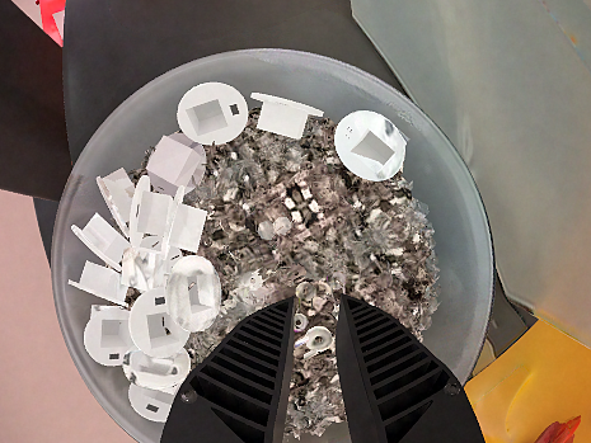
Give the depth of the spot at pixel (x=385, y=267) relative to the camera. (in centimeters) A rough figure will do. Roughly 14 cm.
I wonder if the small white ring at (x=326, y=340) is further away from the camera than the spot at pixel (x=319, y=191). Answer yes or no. No.
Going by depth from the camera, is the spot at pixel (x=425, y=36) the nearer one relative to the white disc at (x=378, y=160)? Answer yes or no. Yes.
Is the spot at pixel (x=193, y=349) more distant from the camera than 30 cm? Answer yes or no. No.
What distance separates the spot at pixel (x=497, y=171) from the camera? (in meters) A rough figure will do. Roughly 0.11 m.
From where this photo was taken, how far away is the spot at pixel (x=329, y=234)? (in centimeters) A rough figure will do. Roughly 14 cm.
